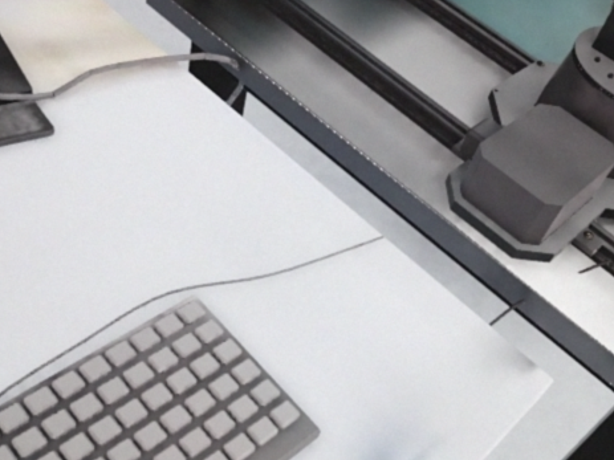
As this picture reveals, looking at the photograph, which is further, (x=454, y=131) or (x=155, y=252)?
(x=454, y=131)

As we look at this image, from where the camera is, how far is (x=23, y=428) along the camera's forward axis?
478 millimetres

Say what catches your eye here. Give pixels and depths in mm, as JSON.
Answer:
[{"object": "dark grey rectangular slab", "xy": [11, 121], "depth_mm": 647}]

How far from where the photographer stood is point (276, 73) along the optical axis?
0.750 meters

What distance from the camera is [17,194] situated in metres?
0.609

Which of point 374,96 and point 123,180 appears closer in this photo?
point 123,180

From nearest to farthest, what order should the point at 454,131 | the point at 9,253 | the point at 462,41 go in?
the point at 9,253 → the point at 454,131 → the point at 462,41

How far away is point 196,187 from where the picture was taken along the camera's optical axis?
649 millimetres

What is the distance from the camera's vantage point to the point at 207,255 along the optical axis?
60.6 centimetres

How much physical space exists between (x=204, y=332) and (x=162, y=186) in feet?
0.499

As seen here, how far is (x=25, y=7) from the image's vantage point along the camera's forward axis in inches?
29.84

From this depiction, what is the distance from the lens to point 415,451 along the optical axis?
53.0cm

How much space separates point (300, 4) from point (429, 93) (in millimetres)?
155

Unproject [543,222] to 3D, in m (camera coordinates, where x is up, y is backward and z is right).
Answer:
(0.006, -0.608, 0.180)

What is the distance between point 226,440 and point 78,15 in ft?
1.505

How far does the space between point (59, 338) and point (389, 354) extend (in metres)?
0.228

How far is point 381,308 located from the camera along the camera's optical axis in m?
0.605

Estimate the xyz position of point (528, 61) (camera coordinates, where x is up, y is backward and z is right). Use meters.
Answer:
(0.171, -0.814, 0.225)
